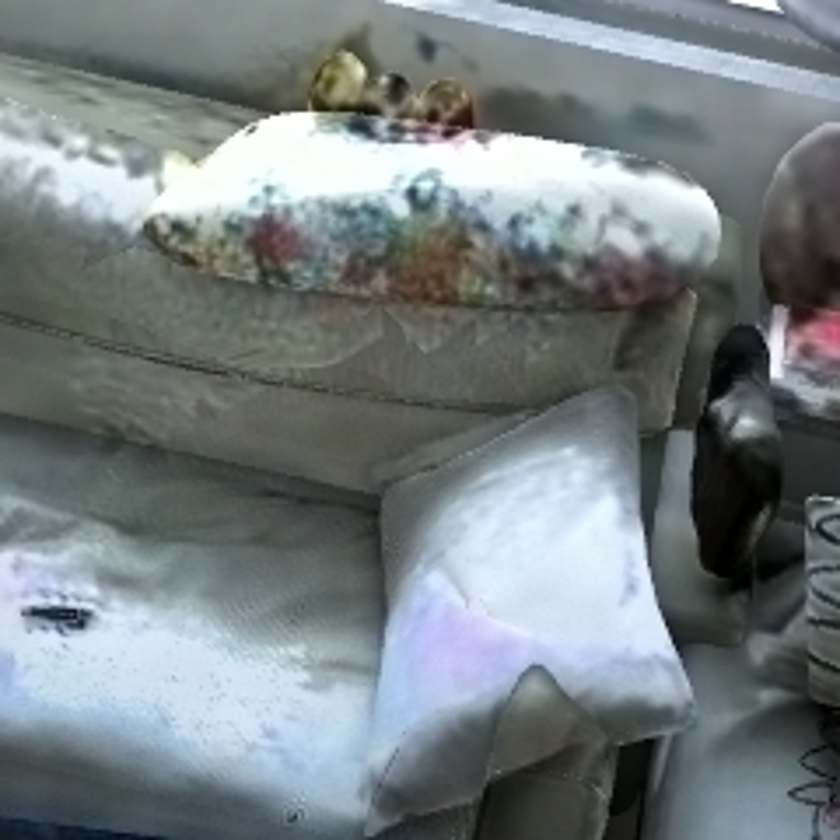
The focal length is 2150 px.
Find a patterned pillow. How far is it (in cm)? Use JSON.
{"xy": [236, 211], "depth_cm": 258.5}
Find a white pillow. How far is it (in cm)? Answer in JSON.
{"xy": [470, 533], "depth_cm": 251.8}
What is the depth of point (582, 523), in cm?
247.2
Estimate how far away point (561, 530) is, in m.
2.471
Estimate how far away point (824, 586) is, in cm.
244.8
